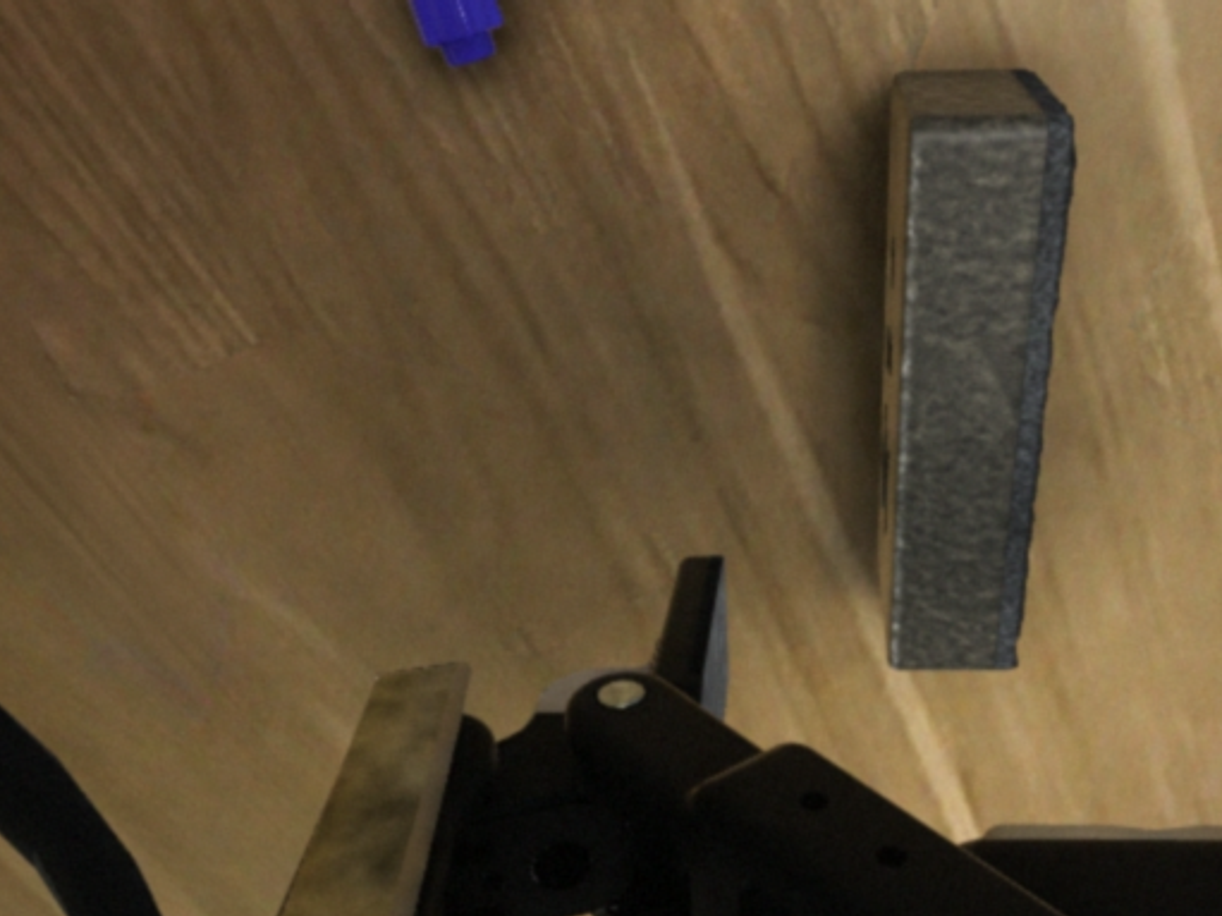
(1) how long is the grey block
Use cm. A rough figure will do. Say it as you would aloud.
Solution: Thirteen centimetres.
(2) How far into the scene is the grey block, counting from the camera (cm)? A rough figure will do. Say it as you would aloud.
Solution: Twenty-one centimetres.
